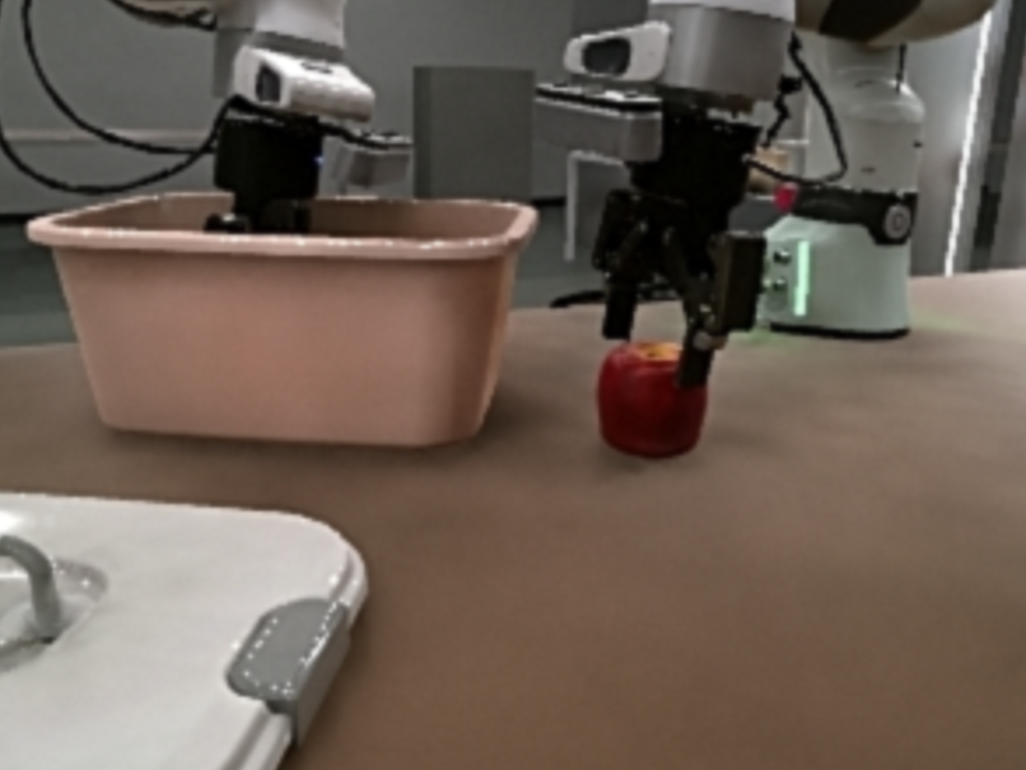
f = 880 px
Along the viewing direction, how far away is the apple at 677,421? It's 0.568 meters away.
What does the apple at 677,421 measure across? Roughly 0.072 meters.
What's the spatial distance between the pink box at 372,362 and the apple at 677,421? About 0.199 meters, straight-line.
